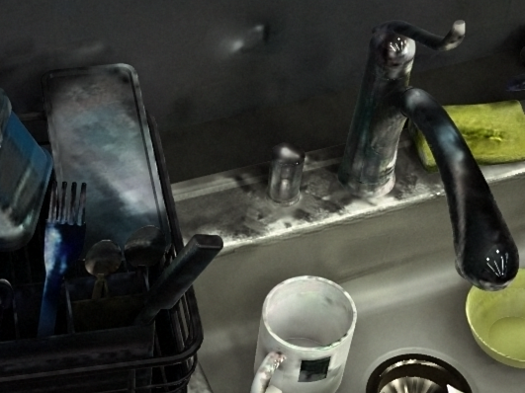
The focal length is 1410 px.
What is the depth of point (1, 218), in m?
1.091
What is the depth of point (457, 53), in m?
1.469
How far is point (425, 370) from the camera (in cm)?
139.6
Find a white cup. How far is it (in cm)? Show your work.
Pixel: (316, 342)
Opposite edges: (258, 337), (348, 349)
Apparent span = √((348 − 258)² + (349 − 337)²) = 91 px
True span ≈ 8.4 cm
Distance = focal length × true span ÷ apparent span = 1410 × 8.4 ÷ 91 = 130.2 cm
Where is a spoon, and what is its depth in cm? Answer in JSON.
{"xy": [95, 262], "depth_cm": 107.8}
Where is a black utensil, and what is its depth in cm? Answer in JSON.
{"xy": [208, 252], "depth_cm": 97.5}
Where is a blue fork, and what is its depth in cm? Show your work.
Pixel: (68, 231)
Opposite edges: (44, 258), (76, 261)
Apparent span = √((76 − 44)² + (261 − 258)²) = 32 px
True span ≈ 2.5 cm
Distance = focal length × true span ÷ apparent span = 1410 × 2.5 ÷ 32 = 110.2 cm
